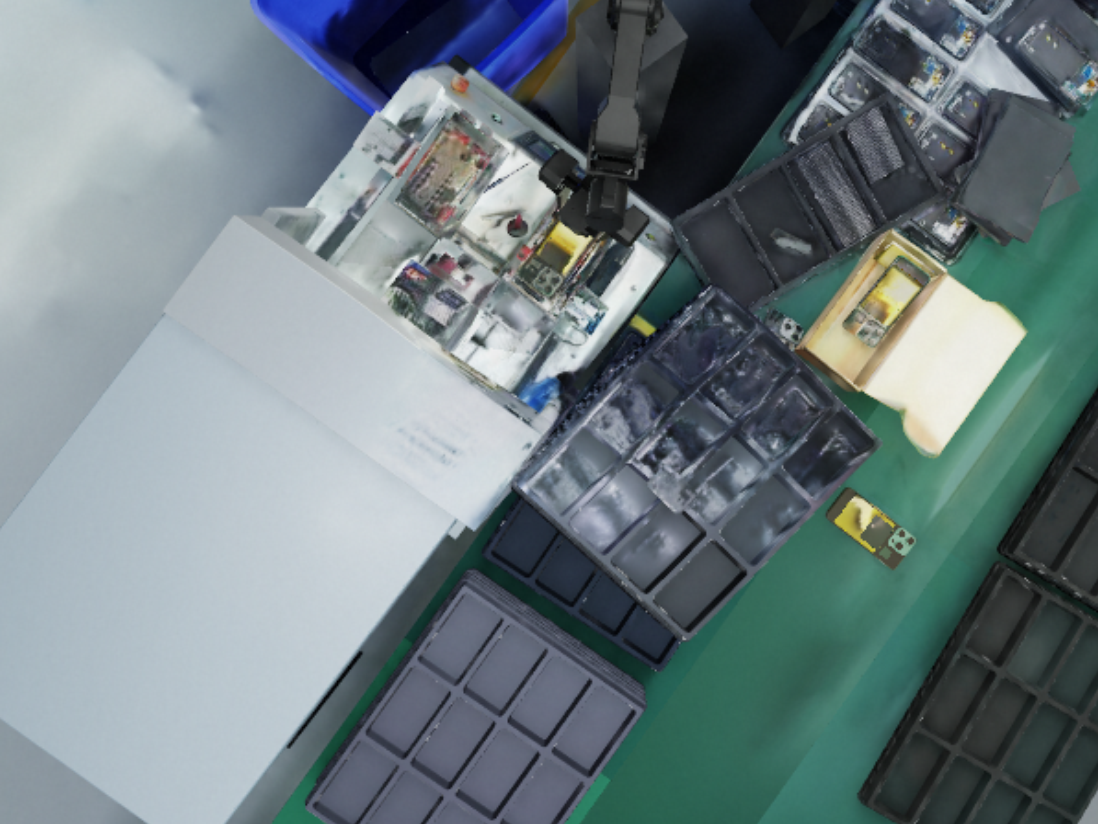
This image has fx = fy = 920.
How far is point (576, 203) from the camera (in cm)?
140.8
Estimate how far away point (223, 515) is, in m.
1.404
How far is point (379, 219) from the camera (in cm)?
160.2
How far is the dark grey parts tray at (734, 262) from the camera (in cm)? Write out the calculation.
True span ~ 44.7 cm
Edges: (696, 275), (918, 143)
Apparent span = sqrt((918 - 696)**2 + (275 - 143)**2) = 258 px
Distance = focal length * true span / apparent span = 920 * 44.7 / 258 = 159.4 cm
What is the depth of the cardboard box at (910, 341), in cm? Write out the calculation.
True span ~ 30.5 cm
Edges: (839, 289), (982, 393)
Apparent span = sqrt((982 - 839)**2 + (393 - 289)**2) = 177 px
Distance = focal length * true span / apparent span = 920 * 30.5 / 177 = 158.5 cm
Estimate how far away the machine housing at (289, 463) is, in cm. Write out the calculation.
True span ~ 129.9 cm
Edges: (64, 763), (545, 123)
Apparent span = sqrt((545 - 64)**2 + (763 - 123)**2) = 801 px
Distance = focal length * true span / apparent span = 920 * 129.9 / 801 = 149.2 cm
